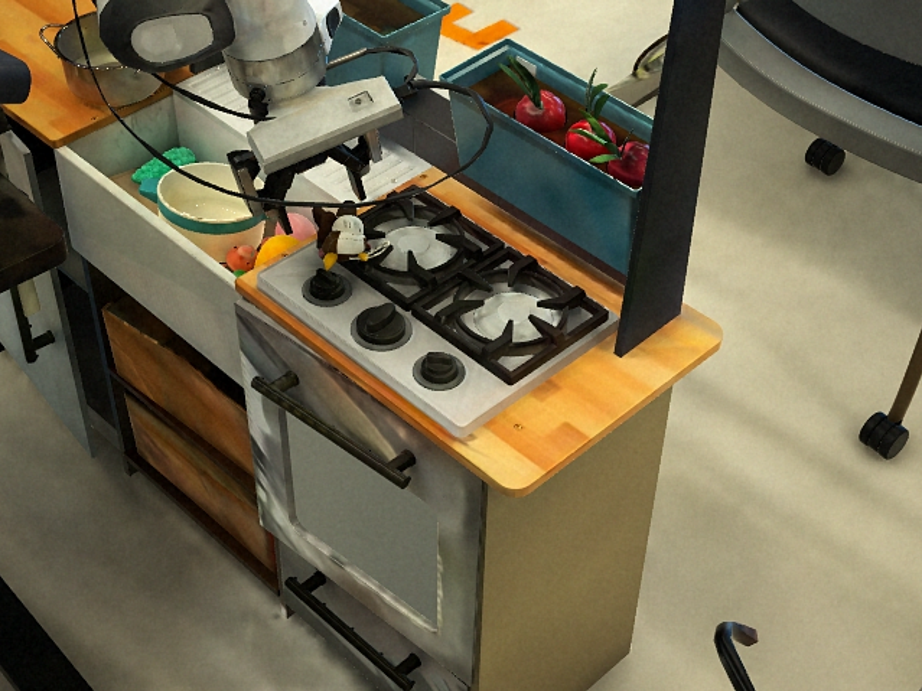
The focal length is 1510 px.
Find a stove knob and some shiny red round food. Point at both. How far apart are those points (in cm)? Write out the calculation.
Stove knob: pixel (381, 331), depth ≈ 142.7 cm
Shiny red round food: pixel (550, 117), depth ≈ 145.7 cm
Difference in the image plane ≈ 26.3 cm
Depth difference = 145.7 - 142.7 = 3.0 cm
Total distance = √(difference in the image plane² + depth difference²) = √(26.3² + 3.0²) = 26.5 cm
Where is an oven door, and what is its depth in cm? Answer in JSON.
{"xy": [312, 482], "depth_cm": 162.5}
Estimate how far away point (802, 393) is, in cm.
222.3
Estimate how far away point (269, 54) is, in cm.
128.6
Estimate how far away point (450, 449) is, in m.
1.359
